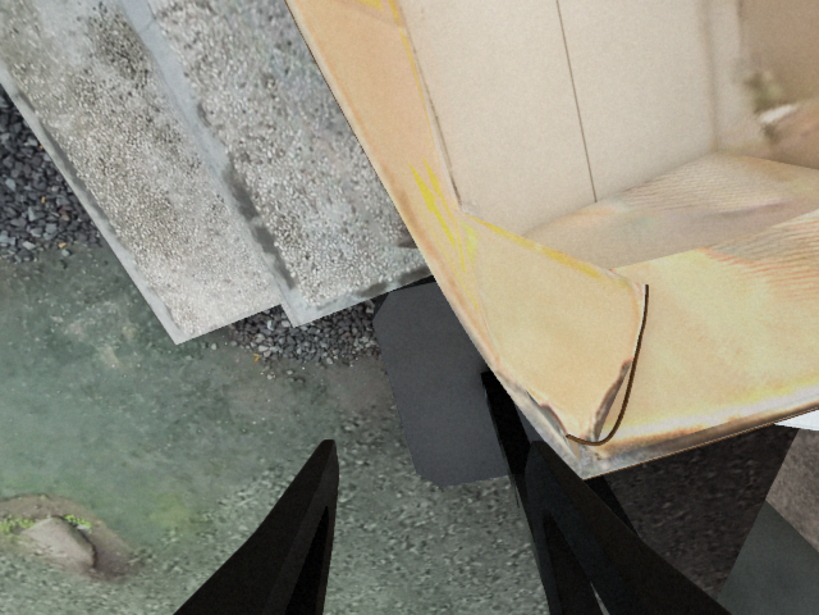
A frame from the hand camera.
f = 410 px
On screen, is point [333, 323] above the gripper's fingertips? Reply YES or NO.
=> YES
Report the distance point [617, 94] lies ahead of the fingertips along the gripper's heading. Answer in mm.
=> 369
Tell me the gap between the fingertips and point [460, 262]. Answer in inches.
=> 4.5
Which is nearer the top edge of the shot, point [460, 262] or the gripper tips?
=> point [460, 262]
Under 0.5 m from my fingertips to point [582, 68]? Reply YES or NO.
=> YES
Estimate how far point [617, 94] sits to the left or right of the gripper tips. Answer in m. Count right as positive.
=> 0.191
